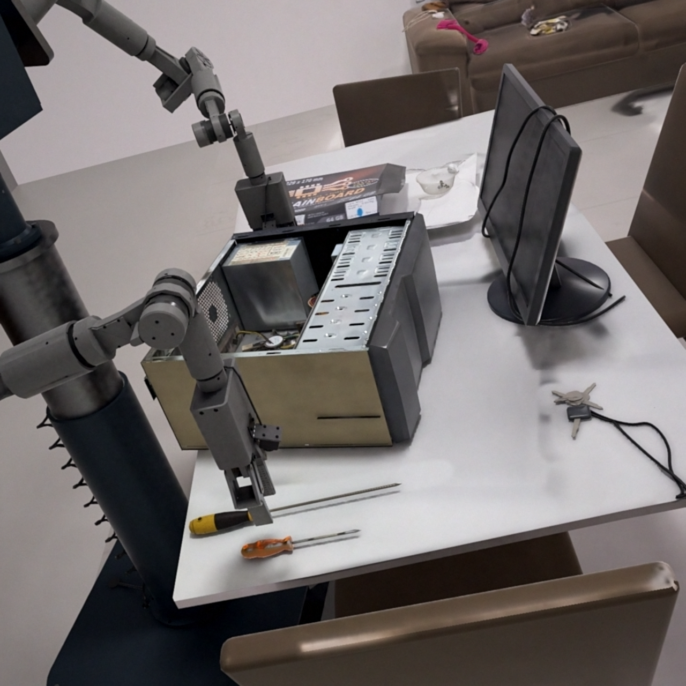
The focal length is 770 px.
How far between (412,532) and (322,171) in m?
1.40

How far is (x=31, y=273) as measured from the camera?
3.941 ft

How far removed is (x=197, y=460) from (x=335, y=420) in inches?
9.99

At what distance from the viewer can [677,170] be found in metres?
1.82

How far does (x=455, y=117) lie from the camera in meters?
2.30

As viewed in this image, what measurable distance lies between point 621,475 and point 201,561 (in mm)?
580

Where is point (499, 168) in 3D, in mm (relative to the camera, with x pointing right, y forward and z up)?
(290, 1422, 323)

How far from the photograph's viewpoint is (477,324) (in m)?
1.38

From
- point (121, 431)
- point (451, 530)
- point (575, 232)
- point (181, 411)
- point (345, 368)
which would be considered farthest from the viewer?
point (575, 232)

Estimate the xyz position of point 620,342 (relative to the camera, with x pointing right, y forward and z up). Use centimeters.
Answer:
(44.6, 123.5, 0.0)

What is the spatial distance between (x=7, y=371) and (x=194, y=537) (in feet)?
1.36

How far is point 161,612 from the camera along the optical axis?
5.438 feet

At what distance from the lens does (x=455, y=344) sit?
1341 millimetres

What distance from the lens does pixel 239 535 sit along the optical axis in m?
1.09

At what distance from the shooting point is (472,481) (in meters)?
1.06

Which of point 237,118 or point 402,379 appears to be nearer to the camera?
point 402,379

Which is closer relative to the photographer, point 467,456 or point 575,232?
point 467,456
